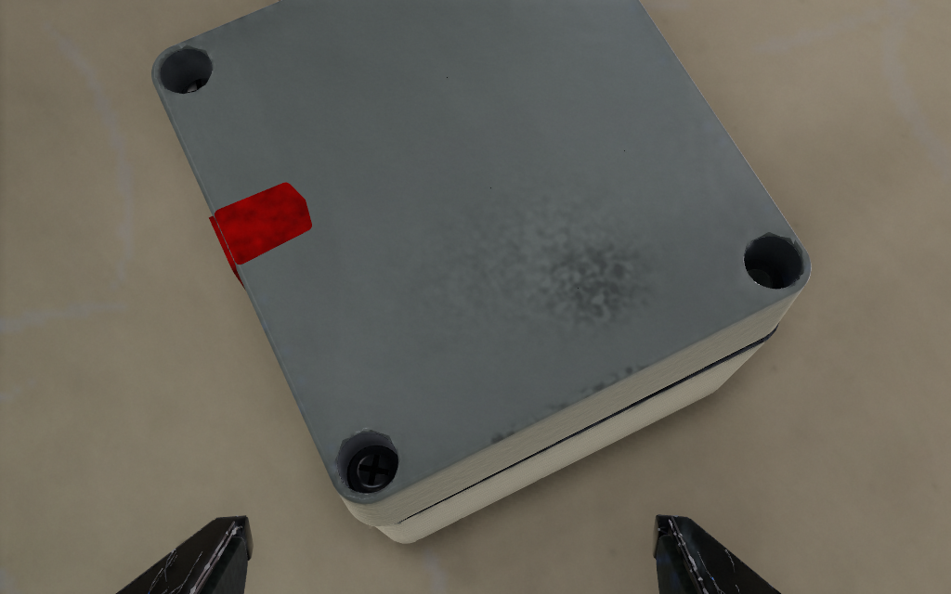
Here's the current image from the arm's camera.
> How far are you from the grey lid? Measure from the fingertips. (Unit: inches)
approximately 1.8 inches
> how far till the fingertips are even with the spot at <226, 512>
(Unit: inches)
approximately 2.1 inches
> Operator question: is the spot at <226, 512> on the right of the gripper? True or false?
false
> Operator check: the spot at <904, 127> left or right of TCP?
right
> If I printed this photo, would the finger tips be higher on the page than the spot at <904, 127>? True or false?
false
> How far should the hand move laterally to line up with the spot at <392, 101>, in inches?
left by 0.4 inches
